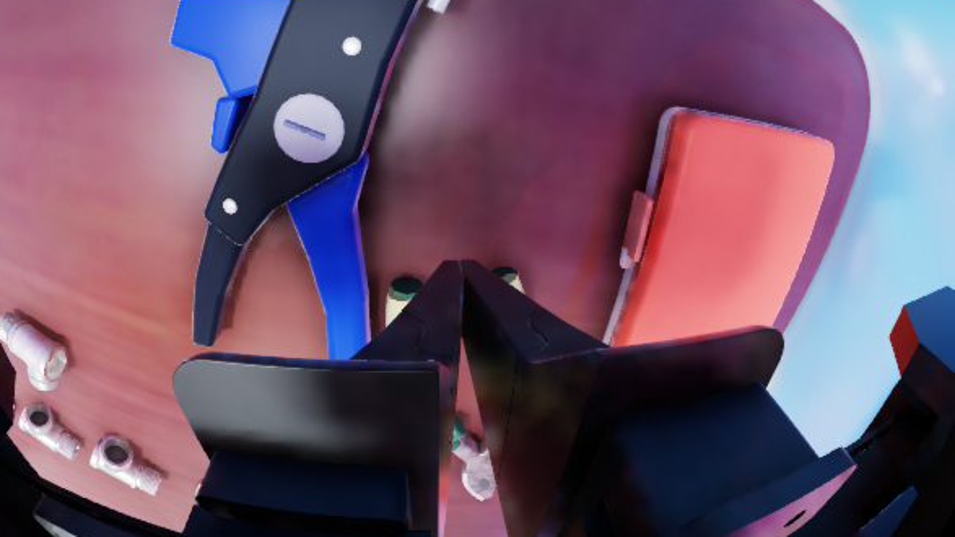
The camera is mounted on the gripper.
(1) How far do I need to slide sideways to line up with the blue black wire stripper at (355, 0)? I need it in m.
Solution: 0.026 m left, approximately.
(2) The silver pipe fitting at (143, 477) — how much sideways and how much up or down to line up? I need it in m.
Solution: The offset is 0.211 m left and 0.190 m down.
(3) Exercise: find the lateral displacement from the fingertips to the red-orange case at (706, 266). I need it in m.
Solution: For the red-orange case at (706, 266): 0.097 m right.
(4) how much the gripper must go left-right, up-down and front-back for touching the spot at (619, 218)? I need it in m.
Solution: Go 0.065 m right, 0.001 m up and 0.038 m forward.
(5) What's the horizontal offset of the spot at (306, 296) from the tool tip in this view? I need it in m.
Solution: 0.056 m left, more or less.
(6) Report the depth value at the silver pipe fitting at (143, 477). I need it in m.
Solution: Roughly 0.203 m from the viewpoint.
